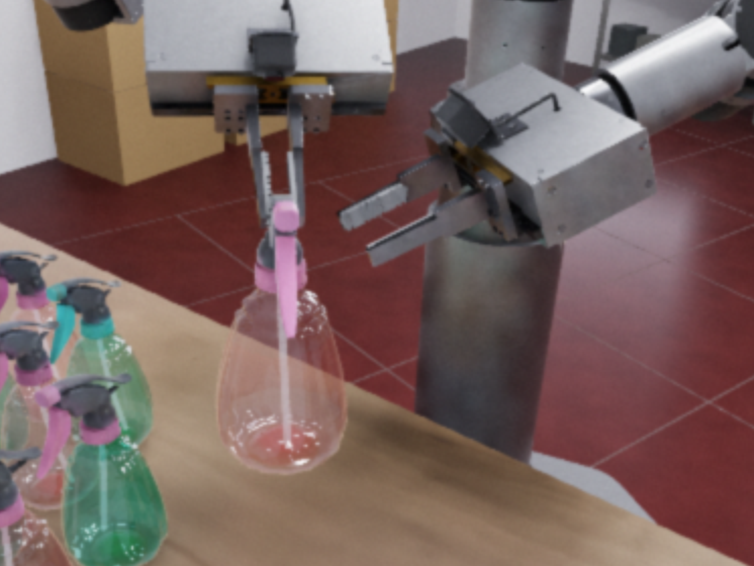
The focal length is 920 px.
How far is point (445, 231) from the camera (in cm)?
54.0
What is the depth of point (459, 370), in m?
1.068
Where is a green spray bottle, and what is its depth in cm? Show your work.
Location: (132, 512)
Edges: (60, 513), (161, 497)
Apparent size = √((161 - 60)² + (513 - 497)²) = 102 px
Actual size ≈ 8.2 cm
Depth = focal length × actual size / apparent size = 920 × 8.2 / 102 = 74.0 cm
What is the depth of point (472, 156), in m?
0.551
